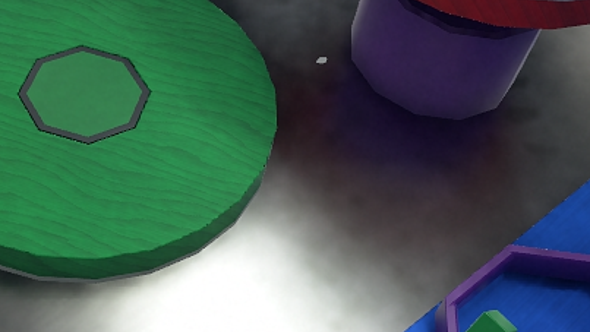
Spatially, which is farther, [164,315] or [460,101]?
[460,101]

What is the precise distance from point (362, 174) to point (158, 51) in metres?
0.090

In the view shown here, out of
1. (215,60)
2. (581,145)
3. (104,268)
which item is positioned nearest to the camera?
(104,268)

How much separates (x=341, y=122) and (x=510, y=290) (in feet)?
0.307

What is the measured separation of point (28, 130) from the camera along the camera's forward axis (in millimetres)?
329

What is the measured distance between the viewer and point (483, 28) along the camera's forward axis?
420 mm

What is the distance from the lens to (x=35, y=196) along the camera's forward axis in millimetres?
313

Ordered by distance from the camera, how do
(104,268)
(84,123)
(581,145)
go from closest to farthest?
(104,268)
(84,123)
(581,145)

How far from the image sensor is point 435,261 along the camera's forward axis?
1.137 feet

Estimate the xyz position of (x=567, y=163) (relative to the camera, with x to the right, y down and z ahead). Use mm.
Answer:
(109, -1, 387)

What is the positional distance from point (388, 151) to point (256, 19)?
0.273ft

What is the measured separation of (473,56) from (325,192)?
0.247 ft

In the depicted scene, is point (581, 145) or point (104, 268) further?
point (581, 145)

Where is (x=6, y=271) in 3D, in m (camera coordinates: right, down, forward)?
(-0.096, 0.035, 0.313)

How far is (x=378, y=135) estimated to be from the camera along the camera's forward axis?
37.9cm

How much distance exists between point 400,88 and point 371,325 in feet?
0.342

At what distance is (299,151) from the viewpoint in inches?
14.42

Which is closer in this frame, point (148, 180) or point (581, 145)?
point (148, 180)

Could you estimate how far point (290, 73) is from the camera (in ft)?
1.281

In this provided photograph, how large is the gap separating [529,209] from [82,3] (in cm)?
19.0

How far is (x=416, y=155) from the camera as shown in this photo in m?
0.376

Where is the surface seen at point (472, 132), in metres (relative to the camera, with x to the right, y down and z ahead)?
(0.071, -0.014, 0.388)

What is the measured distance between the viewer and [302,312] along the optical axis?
32.4 cm
